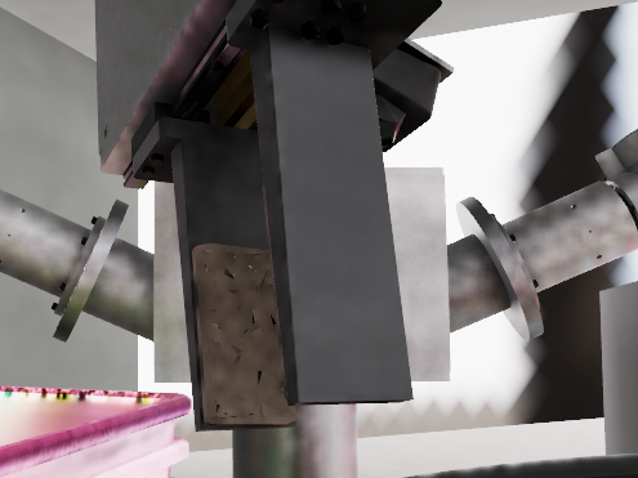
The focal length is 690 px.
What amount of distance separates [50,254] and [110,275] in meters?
0.064

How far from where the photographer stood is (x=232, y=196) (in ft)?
0.615

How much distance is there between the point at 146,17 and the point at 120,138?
3.7cm

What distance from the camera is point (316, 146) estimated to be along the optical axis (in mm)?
144

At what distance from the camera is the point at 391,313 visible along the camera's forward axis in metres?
0.141

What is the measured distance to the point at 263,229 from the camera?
0.620ft

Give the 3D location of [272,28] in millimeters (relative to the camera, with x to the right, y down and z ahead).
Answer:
(-10, -44, 147)

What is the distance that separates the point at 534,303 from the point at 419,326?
11.5cm

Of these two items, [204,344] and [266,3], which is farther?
[204,344]

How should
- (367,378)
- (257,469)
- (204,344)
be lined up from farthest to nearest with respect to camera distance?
(257,469) → (204,344) → (367,378)

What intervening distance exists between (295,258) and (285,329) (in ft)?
0.045

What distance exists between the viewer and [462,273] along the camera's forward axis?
0.754m

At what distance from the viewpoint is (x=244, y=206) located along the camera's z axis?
18.8 cm

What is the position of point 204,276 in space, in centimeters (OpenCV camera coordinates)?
(-2.9, 0.9, 17.2)

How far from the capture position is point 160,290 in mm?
672

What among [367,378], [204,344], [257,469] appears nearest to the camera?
[367,378]

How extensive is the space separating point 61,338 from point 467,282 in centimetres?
43.0

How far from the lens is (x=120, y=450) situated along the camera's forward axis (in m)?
0.240

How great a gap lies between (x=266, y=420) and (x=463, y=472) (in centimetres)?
4.6

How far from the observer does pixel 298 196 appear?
0.137m

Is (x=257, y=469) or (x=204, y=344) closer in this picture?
(x=204, y=344)

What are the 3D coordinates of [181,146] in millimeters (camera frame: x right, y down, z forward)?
(-38, -25, 185)
